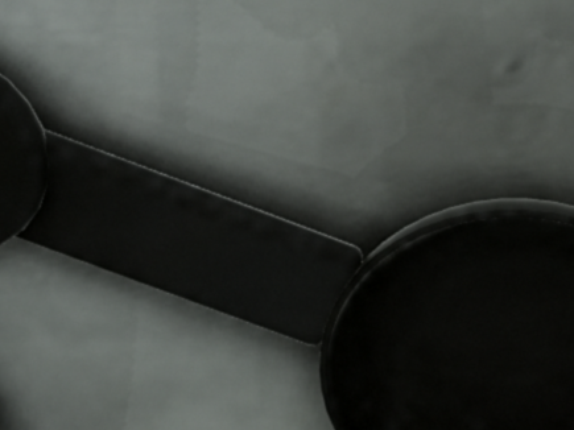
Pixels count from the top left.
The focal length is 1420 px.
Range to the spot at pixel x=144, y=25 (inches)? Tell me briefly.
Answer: I'd estimate 6.9 in.
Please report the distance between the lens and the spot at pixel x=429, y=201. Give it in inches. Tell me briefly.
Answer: Looks like 7.5 in.
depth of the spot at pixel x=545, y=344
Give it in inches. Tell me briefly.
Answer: 7.7 in from the camera.
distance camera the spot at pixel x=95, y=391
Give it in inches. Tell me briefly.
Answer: 8.1 in from the camera.
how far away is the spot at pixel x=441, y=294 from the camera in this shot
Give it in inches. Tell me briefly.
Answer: Roughly 7.7 in from the viewpoint.
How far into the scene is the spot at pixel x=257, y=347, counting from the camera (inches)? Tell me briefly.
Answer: Approximately 8.0 in.
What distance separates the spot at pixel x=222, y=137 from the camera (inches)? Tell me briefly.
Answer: The spot at pixel x=222, y=137 sits about 7.2 in away.
